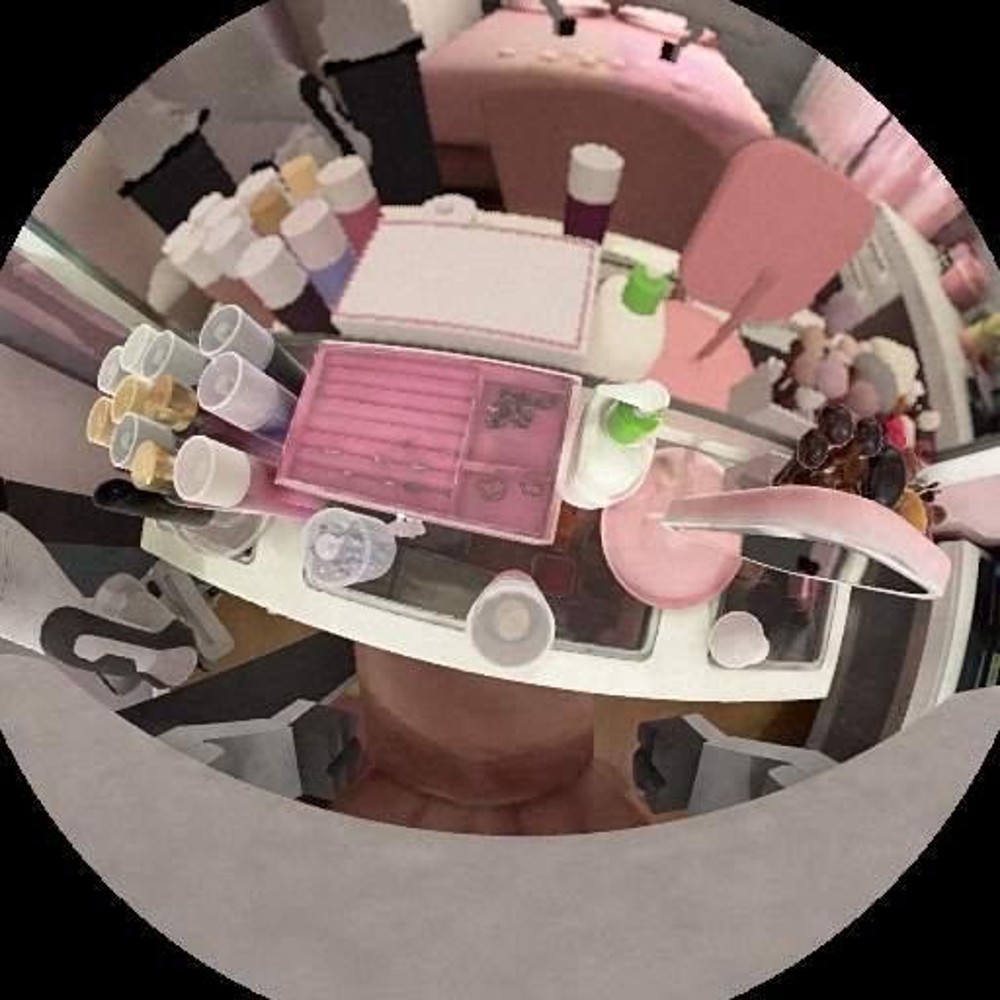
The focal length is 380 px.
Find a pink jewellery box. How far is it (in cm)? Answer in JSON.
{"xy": [446, 430], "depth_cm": 28.9}
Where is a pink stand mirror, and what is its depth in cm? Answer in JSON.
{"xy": [678, 540], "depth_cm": 37.2}
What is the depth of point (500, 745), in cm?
65.1
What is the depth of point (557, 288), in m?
0.20
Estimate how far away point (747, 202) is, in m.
0.10
